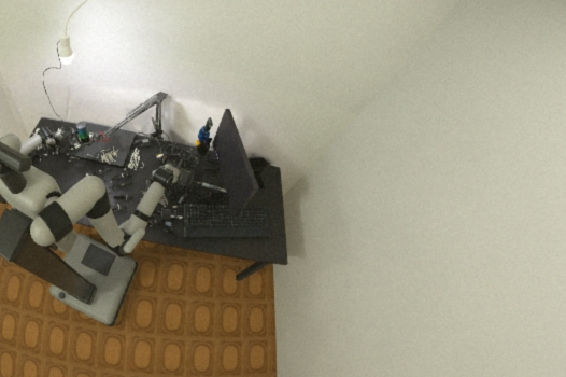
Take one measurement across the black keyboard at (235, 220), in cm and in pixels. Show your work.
Actual size ≈ 44.4 cm
Endpoints: (184, 220), (267, 220)
Size in pixels = 267 − 184 = 83 px
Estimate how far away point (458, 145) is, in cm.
73.8
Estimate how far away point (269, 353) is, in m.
1.779
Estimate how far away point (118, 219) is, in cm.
116.6
